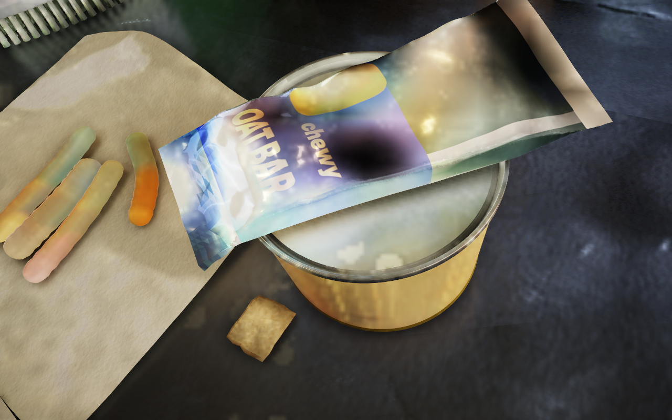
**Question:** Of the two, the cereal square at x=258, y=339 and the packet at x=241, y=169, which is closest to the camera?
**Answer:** Should be the packet.

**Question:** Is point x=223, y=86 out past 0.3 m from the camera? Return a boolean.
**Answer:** false

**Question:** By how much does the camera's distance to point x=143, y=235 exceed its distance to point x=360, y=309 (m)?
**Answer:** 0.054 m.

